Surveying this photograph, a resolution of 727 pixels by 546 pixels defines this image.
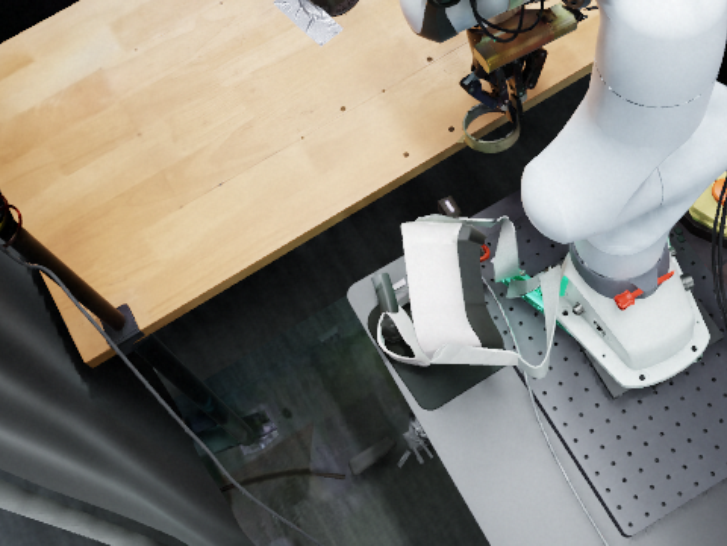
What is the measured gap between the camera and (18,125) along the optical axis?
5.299 ft

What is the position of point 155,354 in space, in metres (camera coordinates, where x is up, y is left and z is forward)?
(-0.133, 0.341, 1.644)

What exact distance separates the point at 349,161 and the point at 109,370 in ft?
2.144

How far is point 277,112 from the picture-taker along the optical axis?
1557 mm

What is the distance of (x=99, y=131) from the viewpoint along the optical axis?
1590 mm

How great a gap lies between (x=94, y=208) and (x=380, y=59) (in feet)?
1.641

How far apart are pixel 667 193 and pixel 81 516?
0.888 m

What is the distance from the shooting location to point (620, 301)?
1192 mm

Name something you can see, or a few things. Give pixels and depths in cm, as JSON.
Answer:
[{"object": "tape roll", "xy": [480, 108], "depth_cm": 144.6}, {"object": "white vr headset", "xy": [464, 338], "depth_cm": 119.4}, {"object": "cylinder", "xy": [393, 319], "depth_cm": 136.7}]

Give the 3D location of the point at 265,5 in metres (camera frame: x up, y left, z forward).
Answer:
(0.440, 0.161, 1.640)

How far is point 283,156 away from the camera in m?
1.525

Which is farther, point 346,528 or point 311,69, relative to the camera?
point 346,528

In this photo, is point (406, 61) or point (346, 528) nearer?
point (406, 61)

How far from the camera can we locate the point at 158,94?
1.601m

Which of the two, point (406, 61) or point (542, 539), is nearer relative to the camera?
point (542, 539)

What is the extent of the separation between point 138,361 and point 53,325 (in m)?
0.576

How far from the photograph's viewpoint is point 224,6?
1.650 meters

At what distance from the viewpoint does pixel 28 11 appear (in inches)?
79.58
